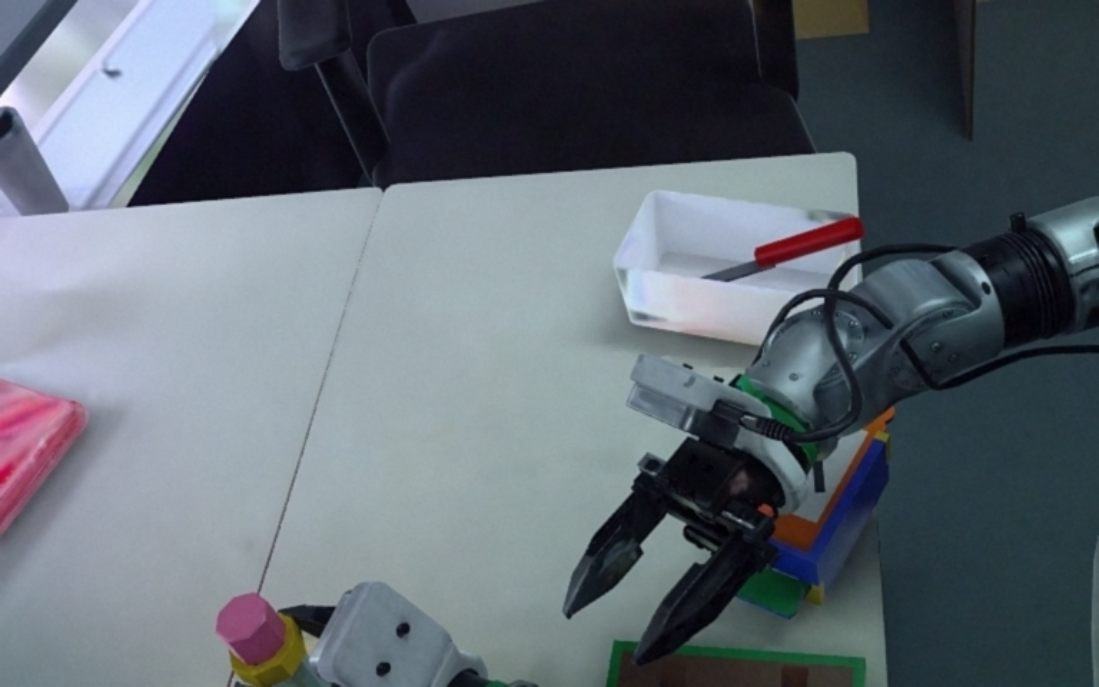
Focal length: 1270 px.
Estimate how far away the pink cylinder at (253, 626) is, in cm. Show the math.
Actual span ~ 2.8 cm
Opposite edges: (230, 650), (272, 608)
Span in pixels = sqrt((272 - 230)**2 + (650 - 608)**2) = 59 px
Depth = focal length * actual span / span in pixels = 1270 * 2.8 / 59 = 60.3 cm
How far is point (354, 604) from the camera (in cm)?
56.1
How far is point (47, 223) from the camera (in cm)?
116.0
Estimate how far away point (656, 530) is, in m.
0.80
